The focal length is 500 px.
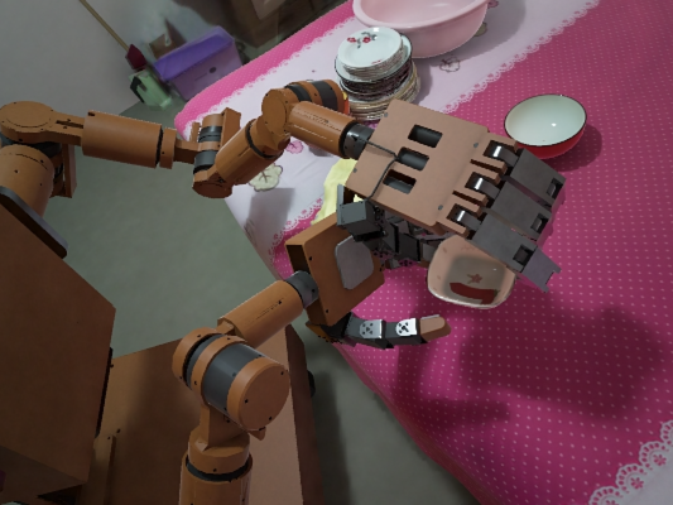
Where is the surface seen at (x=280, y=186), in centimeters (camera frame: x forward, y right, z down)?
(111.3, -12.4, -14.7)

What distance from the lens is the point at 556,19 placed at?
3.884 feet

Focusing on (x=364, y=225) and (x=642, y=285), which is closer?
(x=364, y=225)

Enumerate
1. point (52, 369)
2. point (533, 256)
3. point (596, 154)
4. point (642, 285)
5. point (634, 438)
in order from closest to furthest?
point (533, 256)
point (634, 438)
point (52, 369)
point (642, 285)
point (596, 154)

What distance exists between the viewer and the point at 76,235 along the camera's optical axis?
212.2 cm

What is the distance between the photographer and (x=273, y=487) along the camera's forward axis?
93.1cm

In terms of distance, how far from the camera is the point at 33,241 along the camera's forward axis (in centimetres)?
70.9

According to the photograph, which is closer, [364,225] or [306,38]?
[364,225]

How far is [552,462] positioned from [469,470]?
117 mm

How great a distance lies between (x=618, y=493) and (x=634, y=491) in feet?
0.06

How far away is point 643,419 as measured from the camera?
639 millimetres

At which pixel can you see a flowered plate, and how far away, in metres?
(370, 43), 1.126 metres

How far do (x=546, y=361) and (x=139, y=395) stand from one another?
0.87 meters

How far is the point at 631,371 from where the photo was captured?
0.68 m

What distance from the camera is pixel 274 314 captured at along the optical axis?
555 mm

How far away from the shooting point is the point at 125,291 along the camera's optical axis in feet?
5.98

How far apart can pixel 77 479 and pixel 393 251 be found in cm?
51.7

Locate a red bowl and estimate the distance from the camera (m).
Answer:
[537,126], 0.967 m

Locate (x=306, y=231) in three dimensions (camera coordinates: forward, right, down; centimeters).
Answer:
(63.1, -3.8, -2.6)
